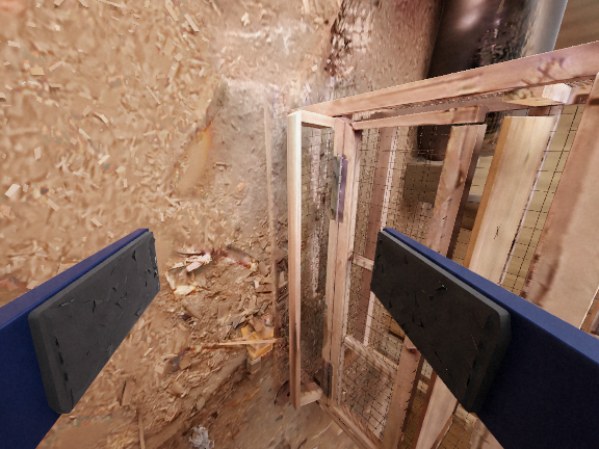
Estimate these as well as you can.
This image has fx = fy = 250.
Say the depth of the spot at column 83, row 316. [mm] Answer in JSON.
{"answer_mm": 49}
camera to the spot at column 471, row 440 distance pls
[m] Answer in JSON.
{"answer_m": 0.293}
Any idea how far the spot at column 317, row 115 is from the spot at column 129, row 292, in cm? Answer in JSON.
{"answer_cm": 37.2}
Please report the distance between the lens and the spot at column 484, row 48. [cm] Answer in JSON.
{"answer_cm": 70.7}
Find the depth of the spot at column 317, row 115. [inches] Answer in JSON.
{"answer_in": 15.1}
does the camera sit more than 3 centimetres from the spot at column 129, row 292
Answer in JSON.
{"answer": true}
